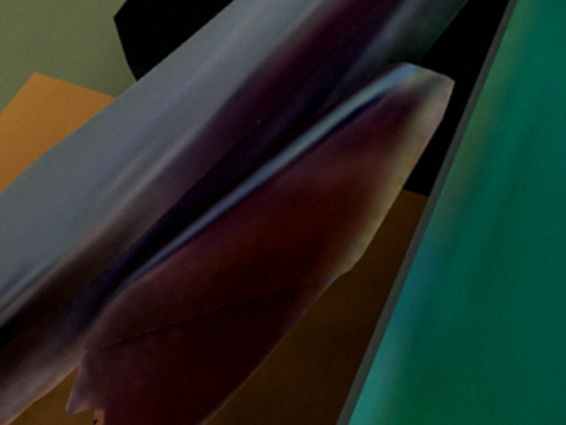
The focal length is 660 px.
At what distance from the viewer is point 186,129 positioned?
0.231m

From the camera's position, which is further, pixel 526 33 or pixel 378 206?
pixel 378 206

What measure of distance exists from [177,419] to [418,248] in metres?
0.155

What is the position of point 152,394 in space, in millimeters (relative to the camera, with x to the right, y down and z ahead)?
(-47, 66, 242)

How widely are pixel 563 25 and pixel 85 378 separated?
20.0cm

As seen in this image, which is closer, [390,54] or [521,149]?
[521,149]

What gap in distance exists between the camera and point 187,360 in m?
0.227

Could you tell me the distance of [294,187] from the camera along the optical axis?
0.209 metres

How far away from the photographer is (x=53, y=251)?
0.831 ft

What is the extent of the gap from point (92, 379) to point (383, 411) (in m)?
0.166

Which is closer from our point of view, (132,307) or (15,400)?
(132,307)

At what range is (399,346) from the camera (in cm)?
11.4

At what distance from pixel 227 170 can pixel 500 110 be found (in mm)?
113

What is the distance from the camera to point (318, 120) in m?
0.223

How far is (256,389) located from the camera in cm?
36.7

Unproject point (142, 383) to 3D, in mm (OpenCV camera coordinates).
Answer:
(-50, 61, 240)

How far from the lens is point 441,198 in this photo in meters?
0.126
